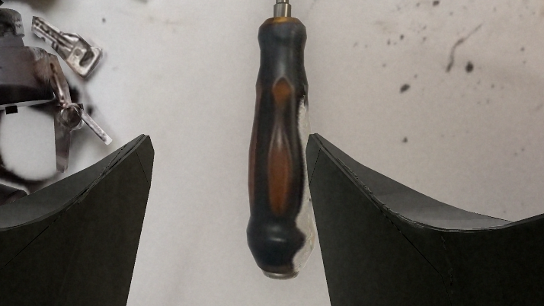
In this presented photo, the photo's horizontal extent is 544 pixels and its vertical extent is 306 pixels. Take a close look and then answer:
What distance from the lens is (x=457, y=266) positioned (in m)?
0.057

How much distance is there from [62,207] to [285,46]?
125 mm

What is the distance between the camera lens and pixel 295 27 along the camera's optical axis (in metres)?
0.179

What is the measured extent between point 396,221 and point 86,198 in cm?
6.3

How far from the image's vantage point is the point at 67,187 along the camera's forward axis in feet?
0.293

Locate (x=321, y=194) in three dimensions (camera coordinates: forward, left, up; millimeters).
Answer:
(130, -14, -12)

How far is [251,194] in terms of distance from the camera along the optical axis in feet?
0.614

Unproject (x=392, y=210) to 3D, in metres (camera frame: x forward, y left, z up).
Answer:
(0.078, -0.021, -0.010)

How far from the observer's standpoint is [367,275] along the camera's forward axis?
9.2 cm

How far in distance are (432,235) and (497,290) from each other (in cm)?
1.4

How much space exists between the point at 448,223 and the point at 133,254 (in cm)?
9.4

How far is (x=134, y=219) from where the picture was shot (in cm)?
12.6

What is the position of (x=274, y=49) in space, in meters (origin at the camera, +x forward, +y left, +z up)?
(0.180, -0.001, 0.047)

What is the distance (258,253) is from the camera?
18.6cm

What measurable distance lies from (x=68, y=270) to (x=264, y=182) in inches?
4.16

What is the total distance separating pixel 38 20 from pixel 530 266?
0.725ft

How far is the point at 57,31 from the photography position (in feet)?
0.637

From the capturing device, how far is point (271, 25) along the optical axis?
178 mm
